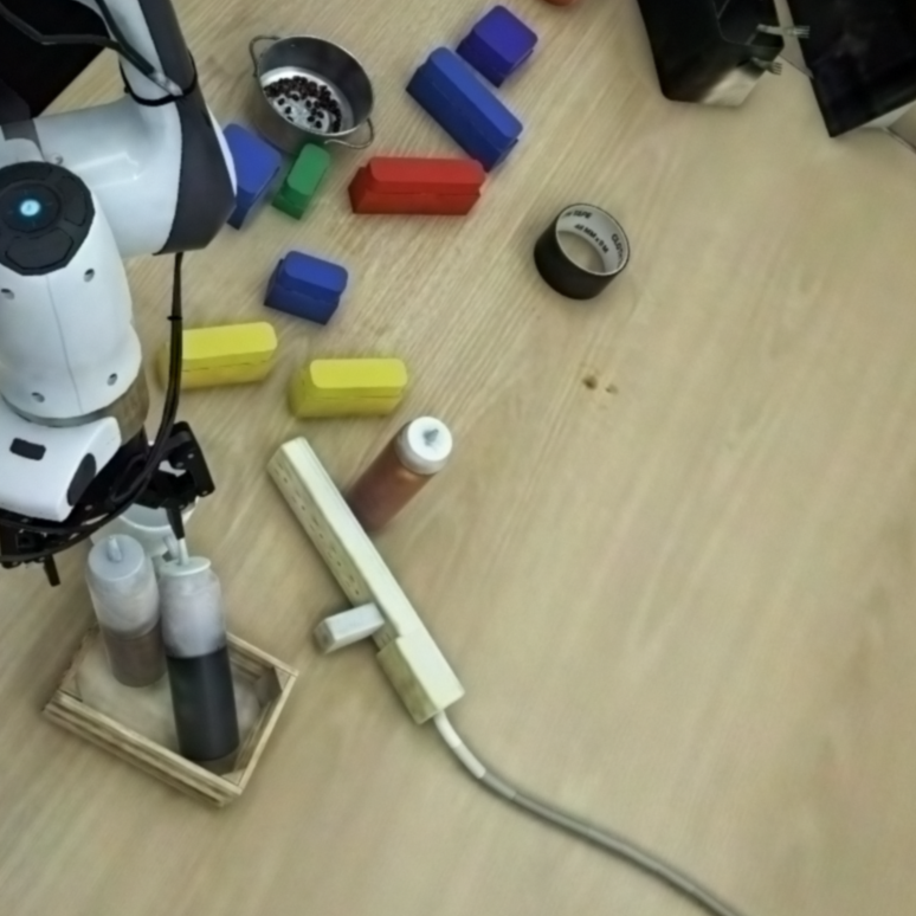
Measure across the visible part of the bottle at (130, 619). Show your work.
True span ≈ 4.6 cm
Edge pixels: (100, 628), (160, 612)
Span in the image = √((160 − 100)² + (628 − 612)²) = 62 px
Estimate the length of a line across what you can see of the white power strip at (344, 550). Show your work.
True span ≈ 26.1 cm
Edge pixels: (280, 446), (442, 709)
Span in the image = √((442 − 280)² + (709 − 446)²) = 309 px
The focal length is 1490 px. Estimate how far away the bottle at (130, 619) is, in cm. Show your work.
Depth = focal length × true span / span in the image = 1490 × 4.6 / 62 = 110.5 cm
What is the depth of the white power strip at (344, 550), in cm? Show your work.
Depth = focal length × true span / span in the image = 1490 × 26.1 / 309 = 125.9 cm
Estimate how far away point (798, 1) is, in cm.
188.2
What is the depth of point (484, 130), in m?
1.545
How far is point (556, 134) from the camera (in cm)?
164.1
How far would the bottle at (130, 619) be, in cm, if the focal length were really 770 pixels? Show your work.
Depth = focal length × true span / span in the image = 770 × 4.6 / 62 = 57.1 cm
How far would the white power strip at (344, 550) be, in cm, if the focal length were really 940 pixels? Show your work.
Depth = focal length × true span / span in the image = 940 × 26.1 / 309 = 79.4 cm
